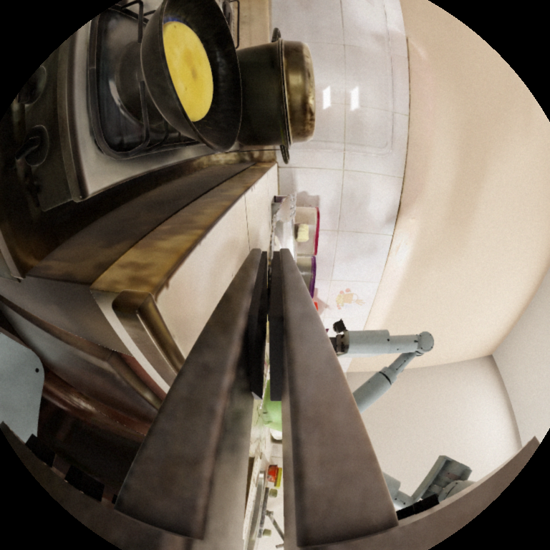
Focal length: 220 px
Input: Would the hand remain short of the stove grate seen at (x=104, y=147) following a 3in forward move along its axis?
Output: No.
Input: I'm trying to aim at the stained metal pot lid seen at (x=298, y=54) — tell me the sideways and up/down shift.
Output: 1.6in right, then 11.4in up.
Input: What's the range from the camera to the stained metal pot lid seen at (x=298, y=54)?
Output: About 8.6in.
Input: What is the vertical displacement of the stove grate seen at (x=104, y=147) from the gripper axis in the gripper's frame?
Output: 3.7in up.
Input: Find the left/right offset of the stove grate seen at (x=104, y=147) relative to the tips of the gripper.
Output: 5.7in left.
